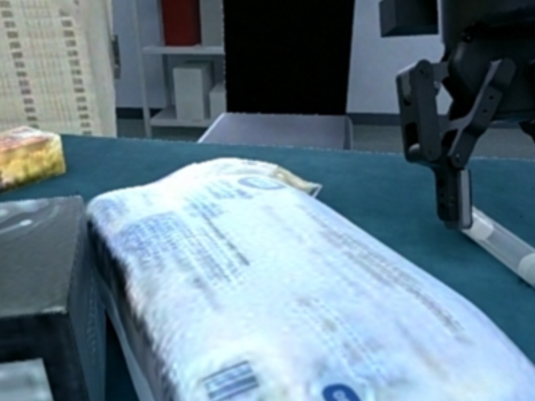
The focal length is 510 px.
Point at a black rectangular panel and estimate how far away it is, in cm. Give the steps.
Position in the image: (310, 26)
Opposite edges: (224, 42), (351, 49)
Apparent size = √((351 - 224)² + (49 - 42)²) = 127 px
Real size ≈ 39.2 cm
Depth = focal length · real size / apparent size = 510 · 39.2 / 127 = 157.4 cm
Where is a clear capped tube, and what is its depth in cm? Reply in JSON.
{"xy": [512, 251], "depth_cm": 33.2}
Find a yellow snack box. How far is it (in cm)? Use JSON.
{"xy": [20, 157], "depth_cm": 48.1}
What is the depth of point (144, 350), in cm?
17.4
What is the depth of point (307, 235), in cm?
20.9
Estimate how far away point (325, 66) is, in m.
1.592
